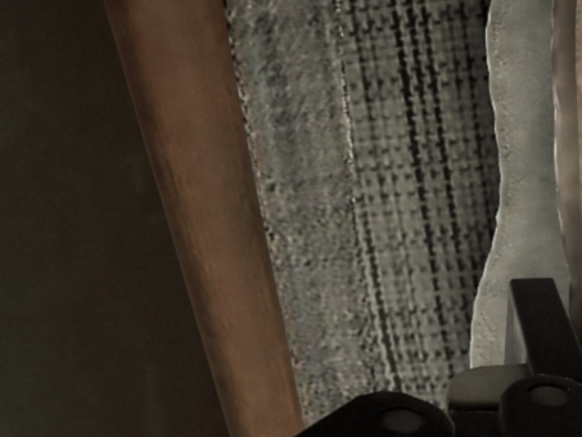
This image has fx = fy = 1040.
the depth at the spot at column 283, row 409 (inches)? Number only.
9.7
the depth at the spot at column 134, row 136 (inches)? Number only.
16.8
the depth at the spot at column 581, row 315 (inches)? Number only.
6.5
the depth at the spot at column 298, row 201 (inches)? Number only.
8.8
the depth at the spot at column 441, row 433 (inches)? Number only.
4.6
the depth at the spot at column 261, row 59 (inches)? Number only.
8.4
